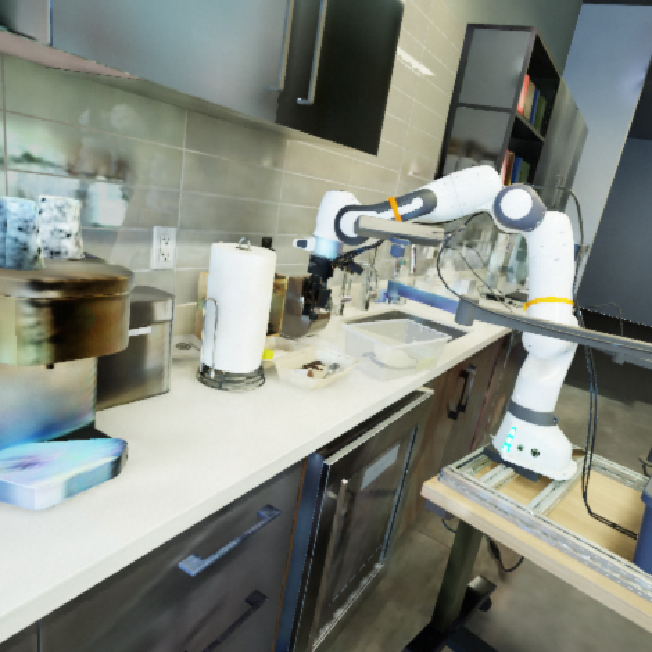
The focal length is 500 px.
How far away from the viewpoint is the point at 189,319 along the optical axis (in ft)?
4.859

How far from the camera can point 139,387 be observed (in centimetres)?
107.6

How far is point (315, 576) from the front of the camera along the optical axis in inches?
45.62

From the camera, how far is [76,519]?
722 millimetres

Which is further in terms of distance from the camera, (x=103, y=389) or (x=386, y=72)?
(x=386, y=72)

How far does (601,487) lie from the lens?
125.7 centimetres

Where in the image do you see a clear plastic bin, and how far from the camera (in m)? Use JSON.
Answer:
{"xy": [416, 347], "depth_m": 1.451}

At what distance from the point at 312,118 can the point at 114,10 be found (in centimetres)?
48.9

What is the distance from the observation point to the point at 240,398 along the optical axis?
1.167 m

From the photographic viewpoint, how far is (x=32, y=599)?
0.593 metres

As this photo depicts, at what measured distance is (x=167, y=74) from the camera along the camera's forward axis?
0.854 meters

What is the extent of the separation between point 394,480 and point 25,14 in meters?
1.314

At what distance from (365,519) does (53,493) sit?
33.92 inches

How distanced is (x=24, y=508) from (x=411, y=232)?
0.747 meters

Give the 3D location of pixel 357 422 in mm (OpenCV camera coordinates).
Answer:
(83, 240, 1202)

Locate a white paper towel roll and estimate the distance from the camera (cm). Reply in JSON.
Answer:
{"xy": [237, 273], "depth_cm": 112.5}

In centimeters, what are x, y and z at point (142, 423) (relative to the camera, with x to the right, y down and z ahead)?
(-34.8, 19.4, 99.8)

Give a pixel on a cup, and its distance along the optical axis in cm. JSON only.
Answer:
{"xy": [15, 218], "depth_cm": 66.9}

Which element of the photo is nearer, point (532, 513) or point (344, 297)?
point (532, 513)

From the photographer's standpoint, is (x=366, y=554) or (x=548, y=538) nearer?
(x=548, y=538)
